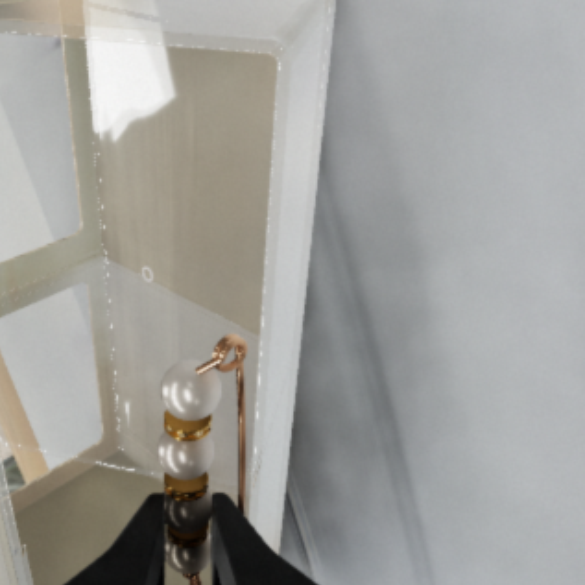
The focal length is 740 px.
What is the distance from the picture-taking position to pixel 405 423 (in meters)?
0.27

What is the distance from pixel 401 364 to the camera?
0.27 metres

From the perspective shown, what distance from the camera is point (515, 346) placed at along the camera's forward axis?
236 millimetres

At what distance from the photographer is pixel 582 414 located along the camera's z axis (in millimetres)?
229

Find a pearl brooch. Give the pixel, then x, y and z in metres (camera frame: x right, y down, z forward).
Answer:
[187,499], at (-0.021, 0.041, 0.141)

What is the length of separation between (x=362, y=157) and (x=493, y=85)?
47mm

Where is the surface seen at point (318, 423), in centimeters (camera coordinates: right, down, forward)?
(1.0, 5.5, 30.4)

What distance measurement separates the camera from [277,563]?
10.9 centimetres

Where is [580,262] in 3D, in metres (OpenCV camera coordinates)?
(0.075, -0.006, 0.216)

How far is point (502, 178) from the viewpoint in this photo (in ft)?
0.73

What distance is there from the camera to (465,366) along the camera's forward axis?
250 mm

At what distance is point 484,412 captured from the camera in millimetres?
251
